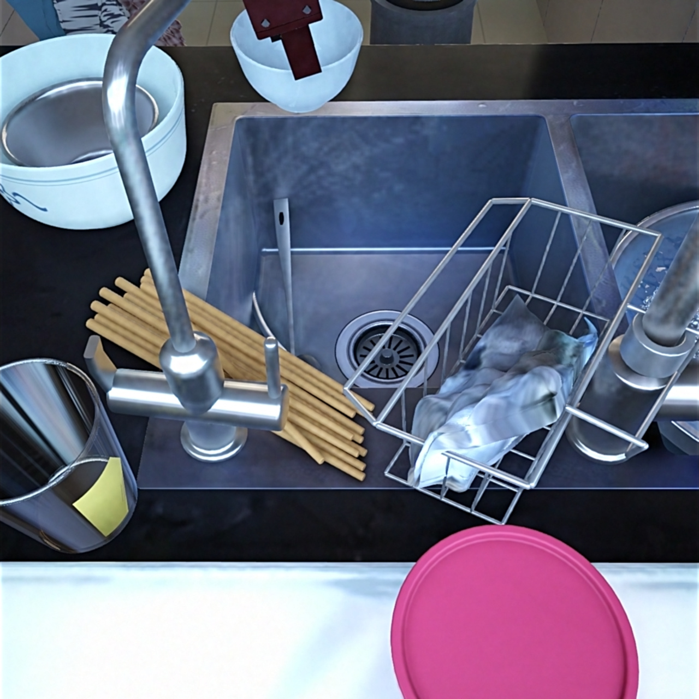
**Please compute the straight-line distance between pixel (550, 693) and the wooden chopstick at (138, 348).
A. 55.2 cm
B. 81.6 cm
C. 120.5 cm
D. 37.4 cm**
D

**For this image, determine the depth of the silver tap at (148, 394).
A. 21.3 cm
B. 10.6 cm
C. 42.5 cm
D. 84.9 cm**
C

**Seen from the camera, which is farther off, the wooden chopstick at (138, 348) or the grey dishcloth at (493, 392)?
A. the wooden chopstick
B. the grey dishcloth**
A

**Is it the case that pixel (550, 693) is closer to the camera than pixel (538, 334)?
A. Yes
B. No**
A

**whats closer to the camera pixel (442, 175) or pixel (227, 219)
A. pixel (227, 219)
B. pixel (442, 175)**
A

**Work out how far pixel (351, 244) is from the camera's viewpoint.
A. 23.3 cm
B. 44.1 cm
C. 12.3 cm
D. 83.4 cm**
D

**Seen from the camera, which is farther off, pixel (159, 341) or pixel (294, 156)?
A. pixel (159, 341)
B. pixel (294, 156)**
B

